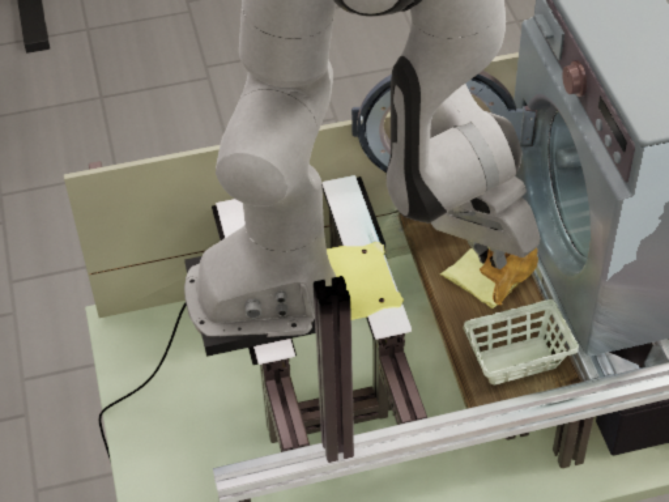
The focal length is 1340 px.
Input: Not the pixel distance, the real one: how far is the surface at <96, 452> from the orange cloth at <514, 273>? In metres, please.
Output: around 1.34 metres
Input: What's the straight distance from the washing machine soap drawer at <548, 25> over to the surface at <664, 20>? In metres, please.
Output: around 0.16 metres
Input: How far away does the washing machine soap drawer at <548, 25> sit from the point where this was shot? In metres, please.
Output: around 1.89 metres
Input: Estimate the camera's range to the washing machine dial at <578, 88>. In metres, please.
Output: around 1.81 metres
Input: need distance the white plastic basket at <510, 365> to the washing machine dial at <578, 88>
In metres, please.
Output: around 0.46 metres
